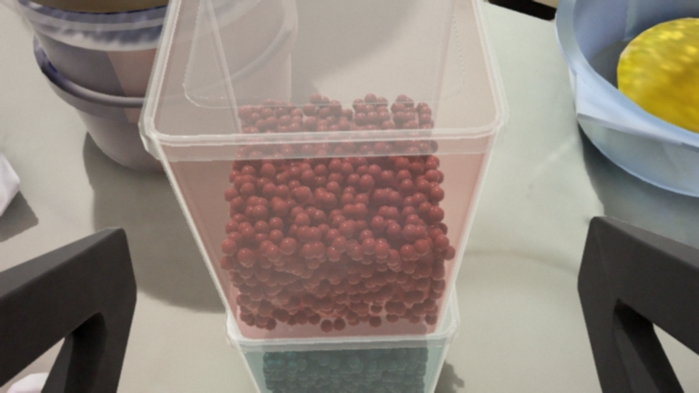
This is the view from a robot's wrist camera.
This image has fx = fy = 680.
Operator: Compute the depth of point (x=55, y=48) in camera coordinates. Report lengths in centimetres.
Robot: Its depth is about 22.3 cm.
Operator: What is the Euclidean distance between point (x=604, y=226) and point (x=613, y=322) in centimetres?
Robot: roughly 1.4 cm
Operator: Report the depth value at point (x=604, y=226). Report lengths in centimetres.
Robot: 10.1 cm or so.
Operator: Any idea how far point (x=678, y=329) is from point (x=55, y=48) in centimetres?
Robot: About 20.7 cm, straight-line.
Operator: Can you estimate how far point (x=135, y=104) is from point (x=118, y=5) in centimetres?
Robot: Close to 4.0 cm.
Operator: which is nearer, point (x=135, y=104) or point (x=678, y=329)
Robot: That's point (x=678, y=329).
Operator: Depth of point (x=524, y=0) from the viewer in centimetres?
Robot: The camera is 146.1 cm from point (x=524, y=0).
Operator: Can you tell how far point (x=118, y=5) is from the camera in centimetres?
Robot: 19.8 cm, roughly.
